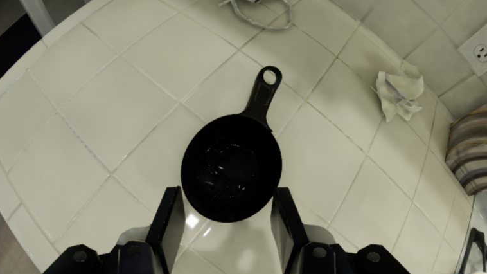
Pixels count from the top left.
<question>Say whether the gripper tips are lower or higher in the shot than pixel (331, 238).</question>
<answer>Higher.</answer>
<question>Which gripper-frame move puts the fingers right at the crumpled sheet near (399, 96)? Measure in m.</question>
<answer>Right: 0.280 m, up: 0.013 m and forward: 0.235 m.</answer>
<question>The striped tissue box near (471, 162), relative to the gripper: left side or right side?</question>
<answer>Right.</answer>
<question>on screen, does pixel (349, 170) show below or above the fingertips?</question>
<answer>Above.</answer>
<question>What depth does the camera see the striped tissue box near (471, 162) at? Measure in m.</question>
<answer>0.262 m.</answer>
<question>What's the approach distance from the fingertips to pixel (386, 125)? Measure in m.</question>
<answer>0.199 m.</answer>
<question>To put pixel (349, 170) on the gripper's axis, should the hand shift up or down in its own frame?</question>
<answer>Down.</answer>
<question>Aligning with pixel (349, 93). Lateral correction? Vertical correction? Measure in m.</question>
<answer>Right: 0.172 m and up: 0.012 m.</answer>
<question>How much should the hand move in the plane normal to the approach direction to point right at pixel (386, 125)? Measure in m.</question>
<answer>Right: 0.235 m and down: 0.027 m.</answer>
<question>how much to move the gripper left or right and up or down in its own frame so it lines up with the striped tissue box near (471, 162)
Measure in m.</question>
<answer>Right: 0.410 m and down: 0.062 m.</answer>
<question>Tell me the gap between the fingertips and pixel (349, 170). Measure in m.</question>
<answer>0.219 m.</answer>
